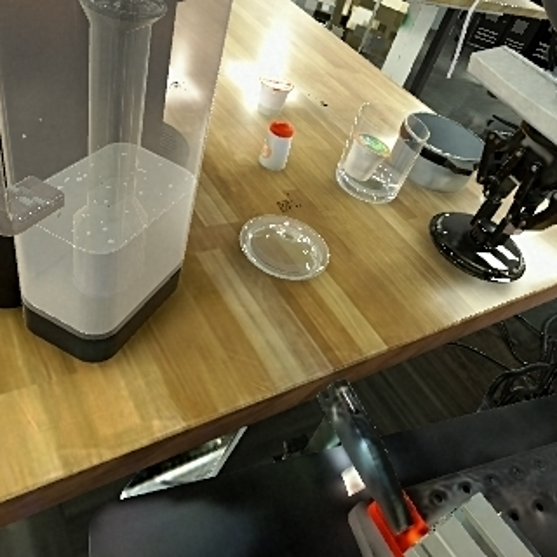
**Please compare the clear container and the water tank and say which is nearer to the camera. Reply in plain English.**
Closer: the water tank

**I'd like the real length of the clear container, please. Reply in plain English.**
I'd put the clear container at 0.13 m.

**Find the true width of the clear container. Reply in plain English.**
Around 0.08 m across.

